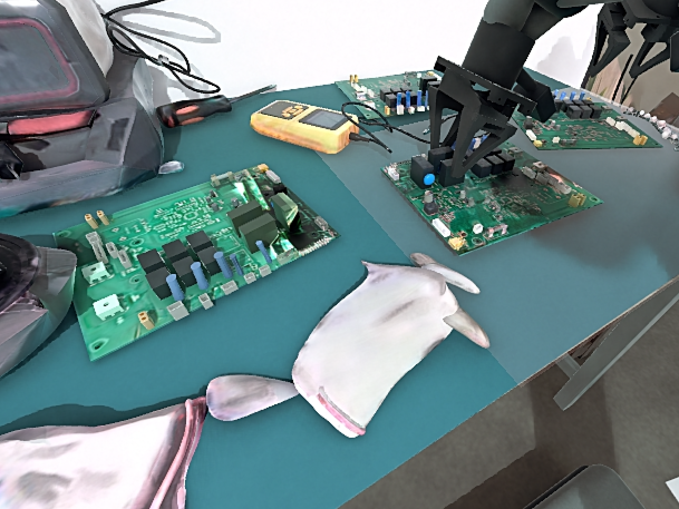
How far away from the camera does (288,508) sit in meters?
0.195

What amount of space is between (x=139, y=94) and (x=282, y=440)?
1.390ft

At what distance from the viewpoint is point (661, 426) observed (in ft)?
2.481

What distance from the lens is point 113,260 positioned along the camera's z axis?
34.9 centimetres

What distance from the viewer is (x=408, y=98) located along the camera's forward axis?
537 millimetres

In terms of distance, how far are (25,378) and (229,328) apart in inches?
4.92

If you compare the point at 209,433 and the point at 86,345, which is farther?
the point at 86,345

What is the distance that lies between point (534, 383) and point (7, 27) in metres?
1.169

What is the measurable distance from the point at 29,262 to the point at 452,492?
885 mm

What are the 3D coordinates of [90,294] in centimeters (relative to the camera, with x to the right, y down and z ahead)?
(-18.6, 3.2, 32.2)

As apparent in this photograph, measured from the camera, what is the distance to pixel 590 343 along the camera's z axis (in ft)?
2.813

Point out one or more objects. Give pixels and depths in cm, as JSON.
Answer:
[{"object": "yellow handheld meter", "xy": [281, 124], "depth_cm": 47.6}, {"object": "white glove", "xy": [135, 490], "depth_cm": 21.1}, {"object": "green circuit board", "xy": [498, 183], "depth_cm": 36.8}]

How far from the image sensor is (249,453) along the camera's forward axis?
0.218 meters

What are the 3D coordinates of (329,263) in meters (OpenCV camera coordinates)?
(-0.001, 0.008, 0.321)

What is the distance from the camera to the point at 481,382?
22.2cm

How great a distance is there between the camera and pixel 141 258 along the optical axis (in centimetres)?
32.3

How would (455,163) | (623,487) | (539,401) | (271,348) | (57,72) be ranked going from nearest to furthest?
1. (271,348)
2. (455,163)
3. (57,72)
4. (623,487)
5. (539,401)

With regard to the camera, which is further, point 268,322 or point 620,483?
point 620,483
